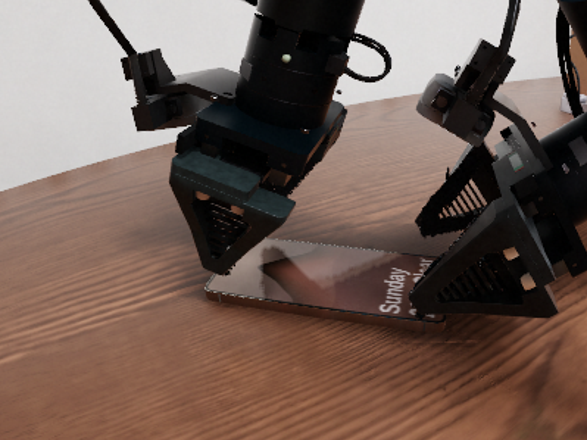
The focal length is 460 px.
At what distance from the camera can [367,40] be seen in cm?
23.4

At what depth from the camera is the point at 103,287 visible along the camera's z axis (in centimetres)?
33.1

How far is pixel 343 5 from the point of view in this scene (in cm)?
21.5

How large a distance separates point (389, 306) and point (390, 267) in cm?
4.6

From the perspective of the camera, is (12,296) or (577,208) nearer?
(577,208)

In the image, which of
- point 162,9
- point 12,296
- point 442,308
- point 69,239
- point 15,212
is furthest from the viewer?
point 162,9

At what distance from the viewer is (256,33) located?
0.232 meters

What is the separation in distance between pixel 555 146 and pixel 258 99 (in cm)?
16.6

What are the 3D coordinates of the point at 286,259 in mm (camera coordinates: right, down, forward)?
(-5, 29, 337)

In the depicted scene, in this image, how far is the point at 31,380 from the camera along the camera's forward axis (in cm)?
24.4

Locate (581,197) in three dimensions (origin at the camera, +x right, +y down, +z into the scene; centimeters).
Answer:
(15.4, -1.3, 21.2)

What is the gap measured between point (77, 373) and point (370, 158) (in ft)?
1.332

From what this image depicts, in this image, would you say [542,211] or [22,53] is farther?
[22,53]

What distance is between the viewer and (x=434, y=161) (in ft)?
1.734

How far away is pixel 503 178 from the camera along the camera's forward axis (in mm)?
218

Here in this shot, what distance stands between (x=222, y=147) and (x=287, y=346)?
12.2 cm

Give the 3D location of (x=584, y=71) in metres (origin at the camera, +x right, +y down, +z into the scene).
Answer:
(0.841, -0.441, 1.099)

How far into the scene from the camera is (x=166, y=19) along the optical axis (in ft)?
1.867

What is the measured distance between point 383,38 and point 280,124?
23.96 inches

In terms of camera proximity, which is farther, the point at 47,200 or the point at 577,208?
the point at 47,200

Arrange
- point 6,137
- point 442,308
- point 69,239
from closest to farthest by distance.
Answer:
point 442,308 < point 69,239 < point 6,137

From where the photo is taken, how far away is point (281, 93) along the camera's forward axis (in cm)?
23.9

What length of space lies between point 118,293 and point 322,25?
0.774 feet
